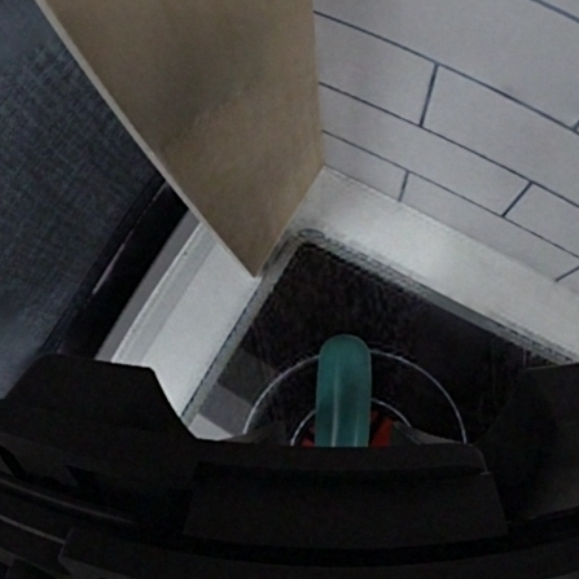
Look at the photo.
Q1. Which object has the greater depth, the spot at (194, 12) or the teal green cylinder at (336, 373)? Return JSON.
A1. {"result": "teal green cylinder at (336, 373)"}

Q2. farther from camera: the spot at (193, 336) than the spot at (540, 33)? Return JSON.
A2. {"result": true}

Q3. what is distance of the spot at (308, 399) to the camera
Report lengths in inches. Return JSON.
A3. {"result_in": 8.0}

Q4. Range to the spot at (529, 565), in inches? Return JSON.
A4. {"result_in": 1.1}

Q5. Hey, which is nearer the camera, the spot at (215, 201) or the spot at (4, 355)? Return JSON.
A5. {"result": "spot at (215, 201)"}

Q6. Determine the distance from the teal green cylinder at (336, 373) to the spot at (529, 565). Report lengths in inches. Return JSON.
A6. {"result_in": 6.1}

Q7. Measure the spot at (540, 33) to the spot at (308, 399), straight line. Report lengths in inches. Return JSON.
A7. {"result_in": 6.9}

